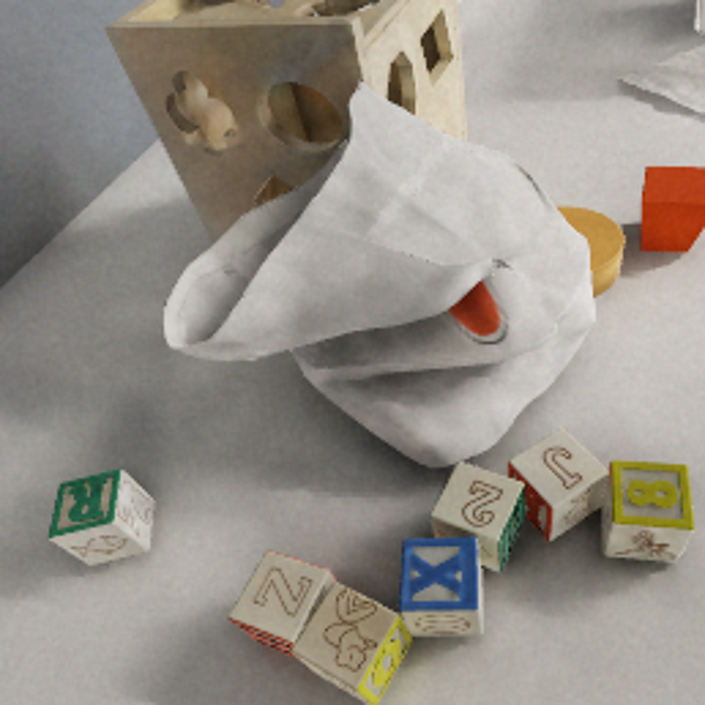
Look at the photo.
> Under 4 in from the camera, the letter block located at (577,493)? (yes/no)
no
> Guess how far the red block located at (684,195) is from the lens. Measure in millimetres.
roughly 320 mm
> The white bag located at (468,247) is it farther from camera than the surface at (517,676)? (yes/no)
yes
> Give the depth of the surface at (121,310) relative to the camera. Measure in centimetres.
roughly 42.5 cm
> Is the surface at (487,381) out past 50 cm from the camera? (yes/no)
no
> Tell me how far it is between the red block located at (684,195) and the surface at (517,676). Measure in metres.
roughly 0.282 m
